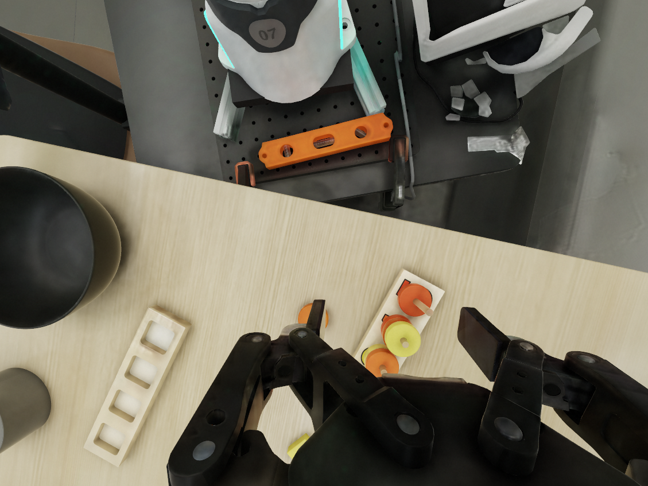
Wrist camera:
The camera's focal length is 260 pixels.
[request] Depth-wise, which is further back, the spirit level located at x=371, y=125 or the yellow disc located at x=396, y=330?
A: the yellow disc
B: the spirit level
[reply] B
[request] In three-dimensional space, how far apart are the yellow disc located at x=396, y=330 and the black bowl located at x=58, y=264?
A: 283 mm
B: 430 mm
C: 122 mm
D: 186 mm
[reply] B
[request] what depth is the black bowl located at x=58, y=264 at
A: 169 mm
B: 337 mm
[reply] B
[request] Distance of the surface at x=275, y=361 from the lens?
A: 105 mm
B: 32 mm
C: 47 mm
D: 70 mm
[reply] A
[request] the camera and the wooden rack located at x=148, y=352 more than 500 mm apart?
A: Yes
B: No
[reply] B
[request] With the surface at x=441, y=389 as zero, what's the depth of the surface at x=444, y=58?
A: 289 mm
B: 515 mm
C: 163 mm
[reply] A
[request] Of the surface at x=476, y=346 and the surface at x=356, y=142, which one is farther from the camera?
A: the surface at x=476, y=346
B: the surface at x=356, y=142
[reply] B
